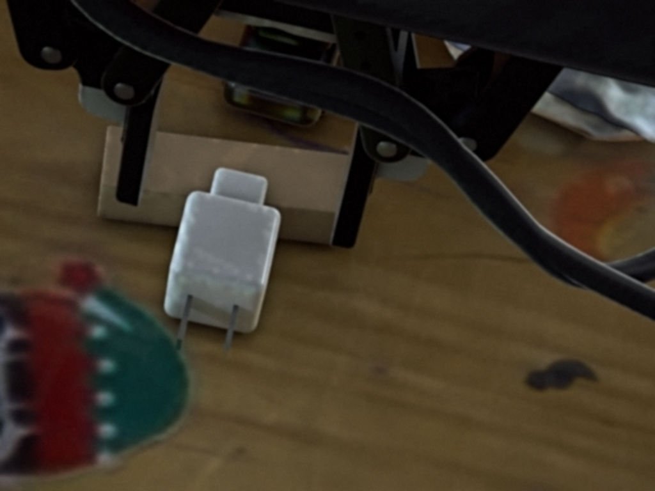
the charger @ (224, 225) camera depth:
46.0 cm.
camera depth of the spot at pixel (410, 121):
26.8 cm.
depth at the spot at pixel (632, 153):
54.8 cm.
